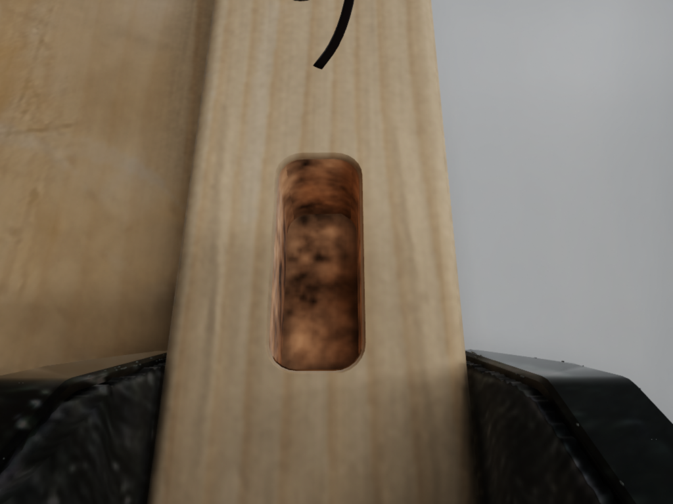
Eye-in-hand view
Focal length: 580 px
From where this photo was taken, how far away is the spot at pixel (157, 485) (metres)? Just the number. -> 0.060
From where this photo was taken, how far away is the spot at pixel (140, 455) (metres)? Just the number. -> 0.060
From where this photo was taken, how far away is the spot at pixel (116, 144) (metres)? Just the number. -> 0.115
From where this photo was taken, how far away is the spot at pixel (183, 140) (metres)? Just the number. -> 0.116
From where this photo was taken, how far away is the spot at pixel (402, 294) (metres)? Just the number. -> 0.069
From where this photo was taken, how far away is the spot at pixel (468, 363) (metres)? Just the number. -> 0.069
